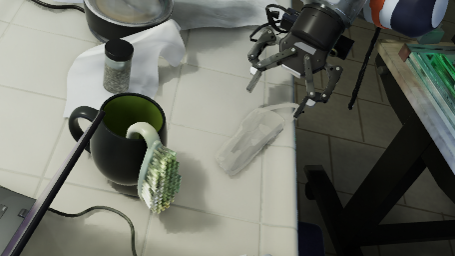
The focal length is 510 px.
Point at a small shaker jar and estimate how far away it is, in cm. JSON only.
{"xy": [119, 85], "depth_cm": 81.0}
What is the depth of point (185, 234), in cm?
68.2
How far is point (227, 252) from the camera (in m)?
0.677
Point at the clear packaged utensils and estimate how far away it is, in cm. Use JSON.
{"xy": [237, 151], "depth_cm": 77.4}
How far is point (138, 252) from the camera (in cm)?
65.1
